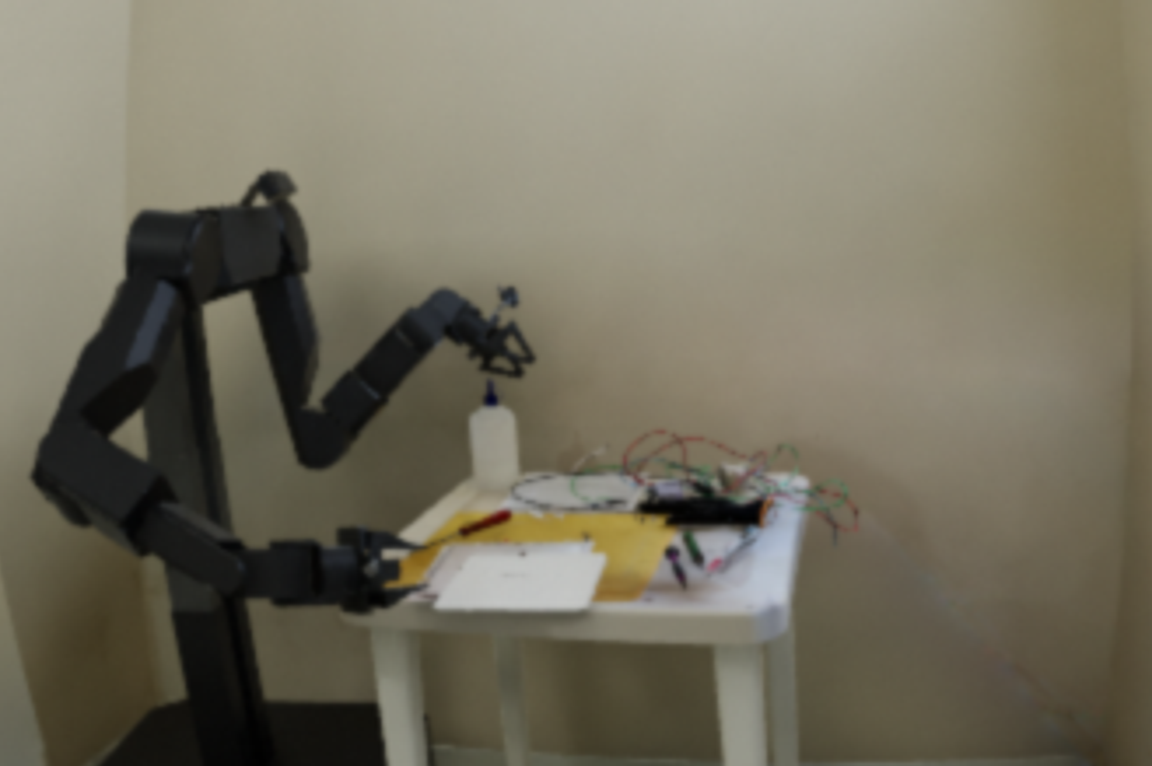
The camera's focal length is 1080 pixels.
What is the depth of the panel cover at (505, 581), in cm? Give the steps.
Actual size ≈ 18.9 cm
Opposite edges: (451, 583), (597, 579)
Size in pixels = sqrt((597 - 451)^2 + (583 - 579)^2) = 146 px
Distance = focal length * actual size / size in pixels = 1080 * 18.9 / 146 = 139.8 cm
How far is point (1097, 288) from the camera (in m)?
1.790
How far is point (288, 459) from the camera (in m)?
2.172
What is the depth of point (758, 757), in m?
1.295
